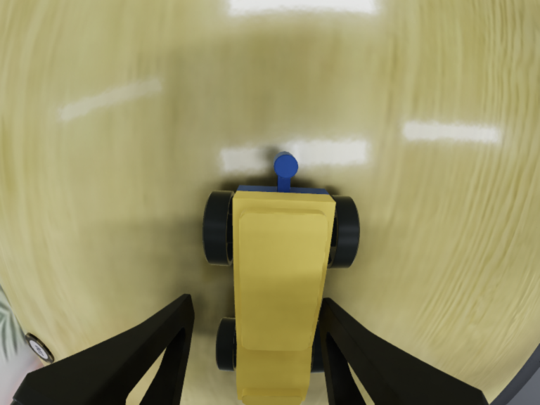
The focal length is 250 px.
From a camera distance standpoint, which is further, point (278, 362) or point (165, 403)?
point (278, 362)

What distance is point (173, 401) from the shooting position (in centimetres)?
6.8

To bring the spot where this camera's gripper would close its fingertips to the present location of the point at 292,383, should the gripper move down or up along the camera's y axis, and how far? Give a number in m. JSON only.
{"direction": "down", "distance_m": 0.031}

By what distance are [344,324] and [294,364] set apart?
35 millimetres

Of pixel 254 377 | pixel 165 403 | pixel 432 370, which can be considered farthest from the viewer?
pixel 254 377

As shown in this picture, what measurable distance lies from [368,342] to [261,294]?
0.121 ft

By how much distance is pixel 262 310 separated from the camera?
8.0 cm

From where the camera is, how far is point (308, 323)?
0.08 metres

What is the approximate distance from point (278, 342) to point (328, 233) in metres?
0.05

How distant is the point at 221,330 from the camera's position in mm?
102

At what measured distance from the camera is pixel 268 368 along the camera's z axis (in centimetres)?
8.9

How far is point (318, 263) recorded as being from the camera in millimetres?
75

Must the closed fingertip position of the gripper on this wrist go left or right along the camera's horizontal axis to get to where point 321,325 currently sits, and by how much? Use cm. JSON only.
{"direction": "right", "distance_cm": 2.8}

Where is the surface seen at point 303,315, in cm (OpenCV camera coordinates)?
(1.2, 3.9, 8.1)

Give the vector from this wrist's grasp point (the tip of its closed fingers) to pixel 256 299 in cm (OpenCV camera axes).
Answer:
(0.2, -1.3, -2.3)

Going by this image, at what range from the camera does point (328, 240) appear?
0.08 metres

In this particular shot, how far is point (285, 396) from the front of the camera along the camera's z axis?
0.08 m

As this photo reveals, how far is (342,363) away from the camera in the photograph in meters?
0.08

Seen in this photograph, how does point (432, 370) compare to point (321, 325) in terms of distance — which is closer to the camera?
point (432, 370)

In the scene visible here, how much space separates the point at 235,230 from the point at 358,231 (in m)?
0.04

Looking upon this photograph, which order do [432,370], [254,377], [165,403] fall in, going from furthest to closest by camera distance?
1. [254,377]
2. [165,403]
3. [432,370]

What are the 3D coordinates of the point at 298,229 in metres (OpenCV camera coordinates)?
(0.008, 0.008, 0.072)

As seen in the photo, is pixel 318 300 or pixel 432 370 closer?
pixel 432 370

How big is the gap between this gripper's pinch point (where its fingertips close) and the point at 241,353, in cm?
2.1

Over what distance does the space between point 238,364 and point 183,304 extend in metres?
0.03

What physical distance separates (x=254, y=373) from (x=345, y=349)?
0.04 metres

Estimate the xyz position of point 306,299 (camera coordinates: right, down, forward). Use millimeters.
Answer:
(12, 32, 79)
